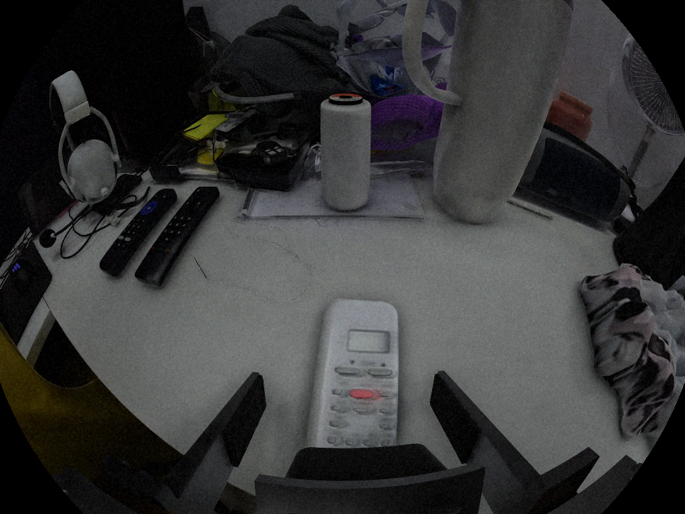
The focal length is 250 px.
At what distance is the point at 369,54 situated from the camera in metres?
0.23

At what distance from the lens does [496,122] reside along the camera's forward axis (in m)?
0.15

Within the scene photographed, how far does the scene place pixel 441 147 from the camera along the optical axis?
21.7cm

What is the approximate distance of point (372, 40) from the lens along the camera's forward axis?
0.920 ft

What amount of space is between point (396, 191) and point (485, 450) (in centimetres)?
25.8

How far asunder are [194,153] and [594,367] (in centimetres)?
53.7

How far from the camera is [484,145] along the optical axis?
17.3cm

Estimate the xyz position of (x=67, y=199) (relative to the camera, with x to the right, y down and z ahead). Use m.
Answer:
(-0.596, -0.124, 0.298)

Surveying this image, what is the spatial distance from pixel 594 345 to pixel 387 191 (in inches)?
10.99

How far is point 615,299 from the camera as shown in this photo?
0.407 feet

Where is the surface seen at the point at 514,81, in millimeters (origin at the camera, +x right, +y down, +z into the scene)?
(127, -129, 122)

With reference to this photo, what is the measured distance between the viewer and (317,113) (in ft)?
1.47

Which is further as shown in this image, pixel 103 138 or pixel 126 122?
pixel 103 138

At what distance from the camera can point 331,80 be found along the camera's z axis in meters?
0.26

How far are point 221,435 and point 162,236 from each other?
0.733 ft

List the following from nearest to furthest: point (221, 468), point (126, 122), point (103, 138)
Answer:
point (221, 468) < point (126, 122) < point (103, 138)

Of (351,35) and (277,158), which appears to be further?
(351,35)
